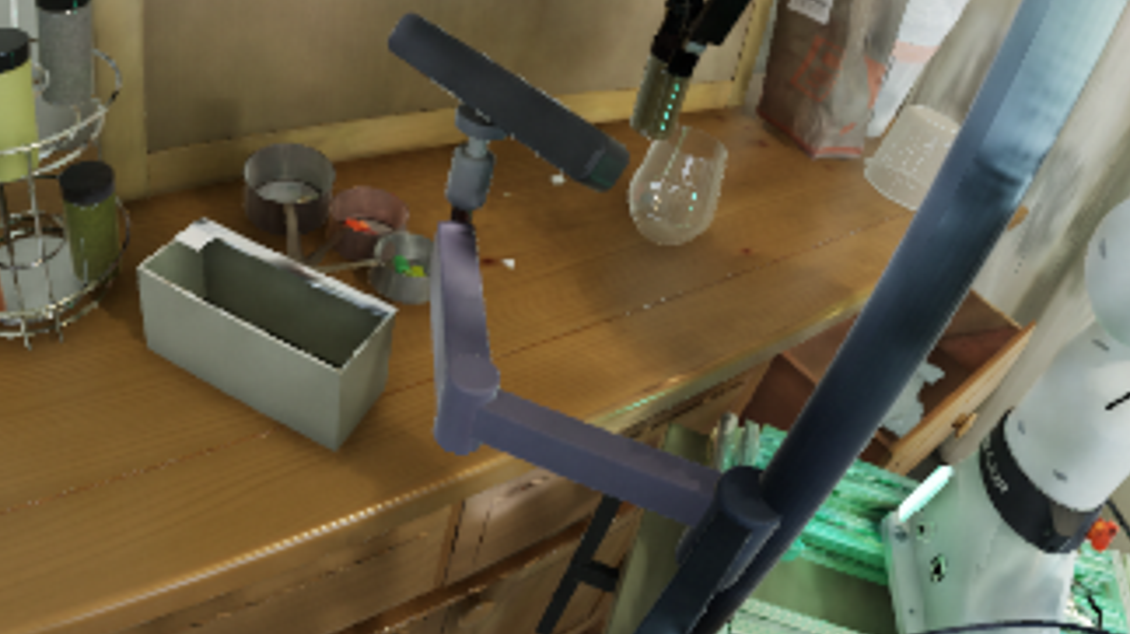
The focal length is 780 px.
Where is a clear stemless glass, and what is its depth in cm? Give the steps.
Location: (666, 208)
Opposite edges: (651, 241), (705, 133)
Apparent size = √((705 − 651)² + (241 − 133)²) = 121 px
True size ≈ 12.5 cm
Depth = focal length × true size ÷ apparent size = 780 × 12.5 ÷ 121 = 80.6 cm
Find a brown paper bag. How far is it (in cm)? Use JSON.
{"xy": [816, 5], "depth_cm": 101.3}
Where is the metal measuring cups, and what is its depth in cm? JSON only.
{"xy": [264, 169], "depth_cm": 67.9}
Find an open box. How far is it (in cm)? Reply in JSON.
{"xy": [204, 327], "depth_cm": 47.0}
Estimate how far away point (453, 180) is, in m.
0.47
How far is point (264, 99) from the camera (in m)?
0.67
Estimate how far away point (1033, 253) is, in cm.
167.1
